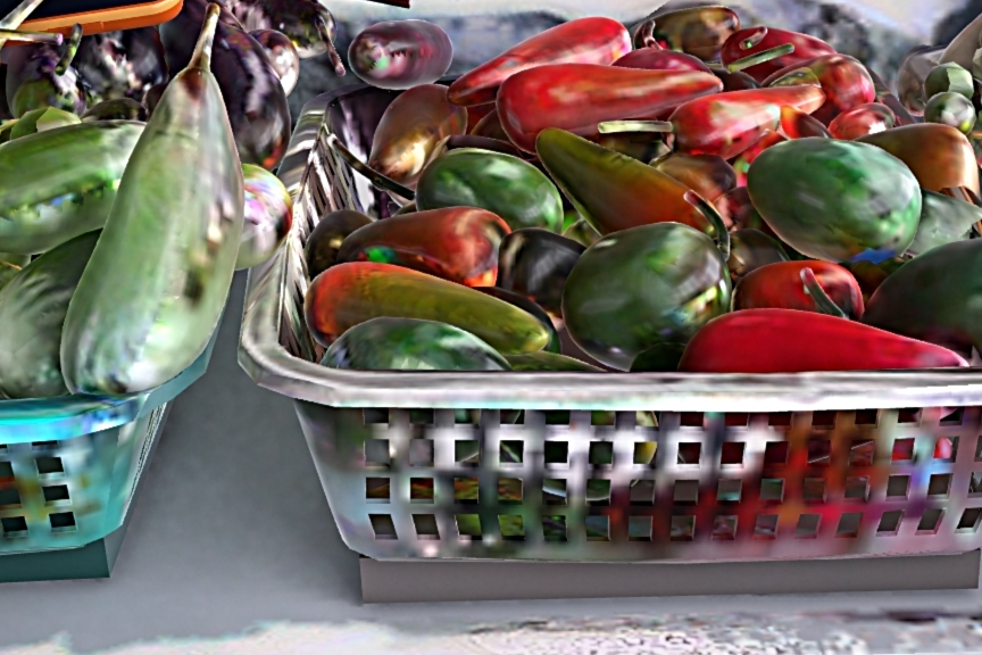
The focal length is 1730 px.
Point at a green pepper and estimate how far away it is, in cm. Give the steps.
Pixel: (613, 309)
Endpoints: (566, 327), (721, 254)
Size in pixels = sqrt((721 - 566)**2 + (327 - 254)**2) = 171 px
Actual size ~ 6.1 cm
Distance from the camera = focal length * actual size / size in pixels = 1730 * 6.1 / 171 = 61.7 cm
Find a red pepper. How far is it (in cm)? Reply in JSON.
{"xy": [721, 135], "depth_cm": 69.3}
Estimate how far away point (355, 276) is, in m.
0.606
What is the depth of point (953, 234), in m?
0.641
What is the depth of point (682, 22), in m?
0.820
